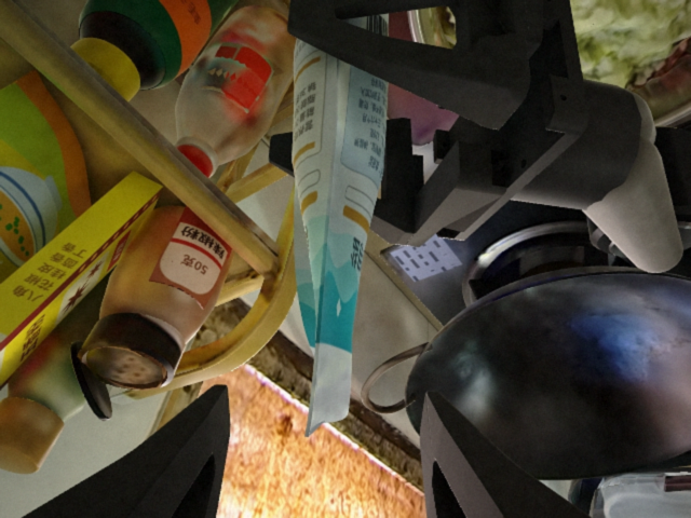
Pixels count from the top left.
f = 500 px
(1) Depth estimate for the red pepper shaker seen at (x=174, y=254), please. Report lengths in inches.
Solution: 11 in.
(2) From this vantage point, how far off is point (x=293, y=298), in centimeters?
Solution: 31 cm.
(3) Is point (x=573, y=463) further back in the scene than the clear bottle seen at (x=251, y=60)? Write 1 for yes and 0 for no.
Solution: 1
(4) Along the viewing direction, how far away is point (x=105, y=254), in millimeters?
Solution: 280 mm.
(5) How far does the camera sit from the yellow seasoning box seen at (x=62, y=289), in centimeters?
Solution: 25 cm.
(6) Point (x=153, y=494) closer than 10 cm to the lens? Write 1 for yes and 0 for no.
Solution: 1
